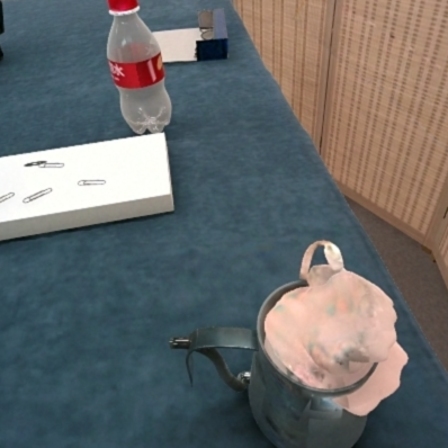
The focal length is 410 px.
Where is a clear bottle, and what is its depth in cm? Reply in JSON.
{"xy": [127, 32], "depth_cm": 42.0}
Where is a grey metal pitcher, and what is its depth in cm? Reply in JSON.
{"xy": [289, 410], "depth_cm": 20.3}
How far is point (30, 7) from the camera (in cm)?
97.7
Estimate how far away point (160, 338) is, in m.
0.292
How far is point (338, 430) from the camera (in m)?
0.207
